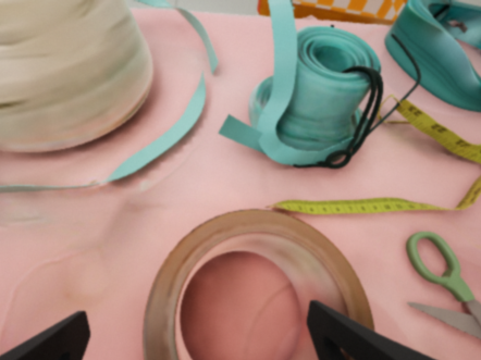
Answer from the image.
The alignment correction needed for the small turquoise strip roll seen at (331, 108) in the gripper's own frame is 9.8 cm right and 9.5 cm up.
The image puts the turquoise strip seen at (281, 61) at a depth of 15.8 cm.
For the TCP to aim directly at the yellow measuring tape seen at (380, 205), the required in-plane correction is 14.3 cm right and 2.3 cm up.
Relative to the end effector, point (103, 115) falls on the left.
